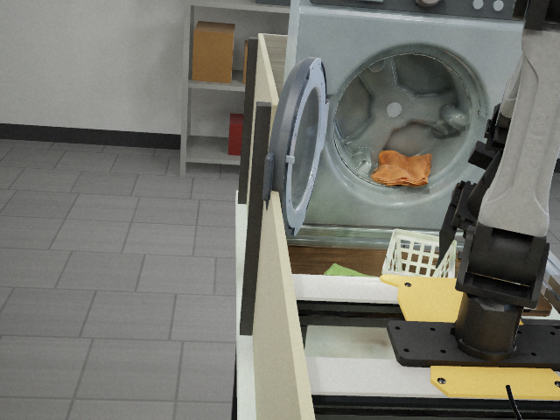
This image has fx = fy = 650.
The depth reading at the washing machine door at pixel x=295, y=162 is eighty-five centimetres.
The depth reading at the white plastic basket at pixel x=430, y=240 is one hundred three centimetres.
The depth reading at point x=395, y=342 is sixty-nine centimetres.
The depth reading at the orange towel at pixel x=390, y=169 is one hundred twelve centimetres.
